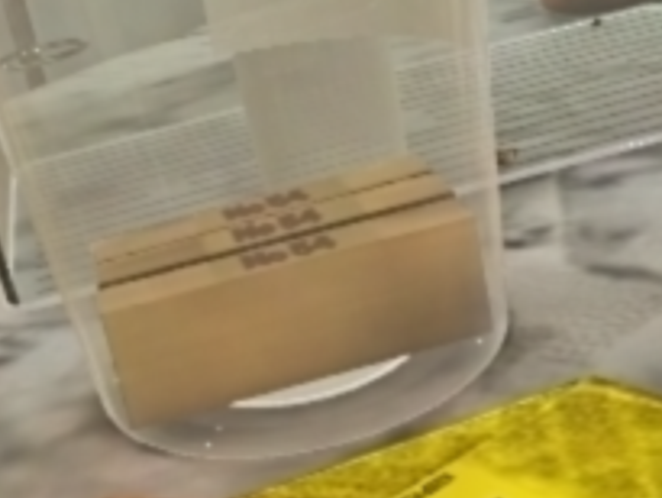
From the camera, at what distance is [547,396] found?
0.785ft

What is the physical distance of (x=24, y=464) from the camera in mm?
258

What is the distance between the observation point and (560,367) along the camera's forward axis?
25.4cm

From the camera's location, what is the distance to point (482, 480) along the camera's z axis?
213 mm

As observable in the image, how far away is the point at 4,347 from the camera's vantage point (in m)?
0.32
